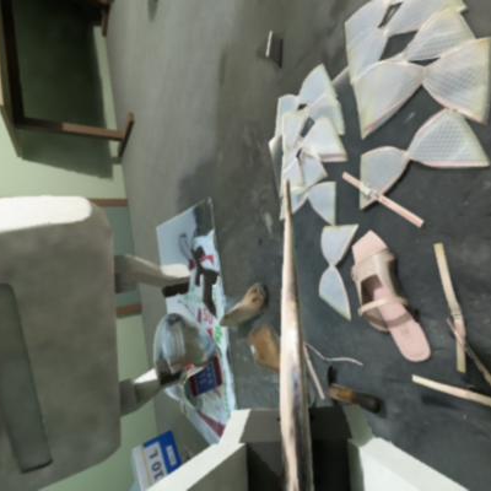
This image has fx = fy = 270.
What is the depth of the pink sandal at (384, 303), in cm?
50.8
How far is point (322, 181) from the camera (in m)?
0.64
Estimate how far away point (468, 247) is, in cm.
42.0
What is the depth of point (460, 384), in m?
0.45
